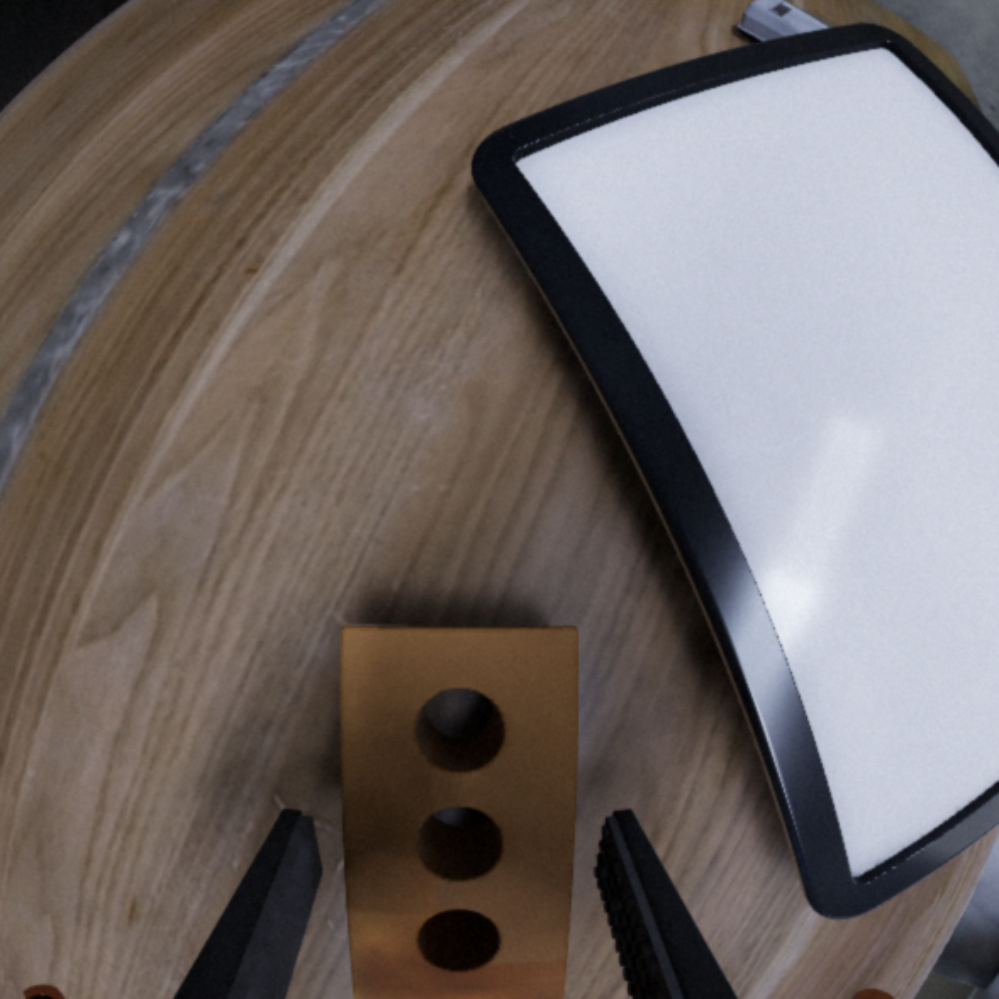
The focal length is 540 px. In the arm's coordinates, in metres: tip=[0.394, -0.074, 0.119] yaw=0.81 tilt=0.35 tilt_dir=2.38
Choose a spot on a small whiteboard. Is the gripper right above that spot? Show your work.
Small whiteboard: at (845, 229)
Where the gripper would land: (457, 801)
Gap right in the picture ≈ 0.121 m
Gap up in the picture ≈ 0.165 m
Picture right, in the arm's axes = (cos(yaw), sin(yaw)) = (cos(0.81), sin(0.81)) = (0.689, 0.724)
Picture up, in the arm's axes = (-sin(yaw), cos(yaw)) = (-0.724, 0.689)
Move = gap right · picture right + gap up · picture up = 0.121 · (0.689, 0.724) + 0.165 · (-0.724, 0.689) = (-0.036, 0.201) m
Target = tip + move = (0.394, -0.074) + (-0.036, 0.201) = (0.358, 0.127) m
Distance to move = √((-0.036)² + 0.201²) = 0.204 m
Lined up (within 0.02 m)? 0.204 ≥ 0.02, so no
